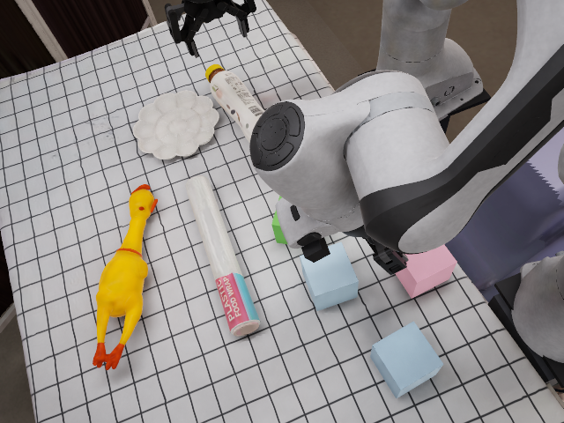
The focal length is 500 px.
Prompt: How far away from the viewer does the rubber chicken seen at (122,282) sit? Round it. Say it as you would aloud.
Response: Eighty centimetres.

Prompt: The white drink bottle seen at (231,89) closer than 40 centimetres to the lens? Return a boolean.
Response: False

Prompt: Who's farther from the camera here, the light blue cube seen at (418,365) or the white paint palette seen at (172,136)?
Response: The white paint palette.

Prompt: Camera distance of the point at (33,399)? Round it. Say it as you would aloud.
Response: Seventy-nine centimetres.

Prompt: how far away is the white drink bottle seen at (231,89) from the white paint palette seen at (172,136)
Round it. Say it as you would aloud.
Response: Sixteen centimetres.

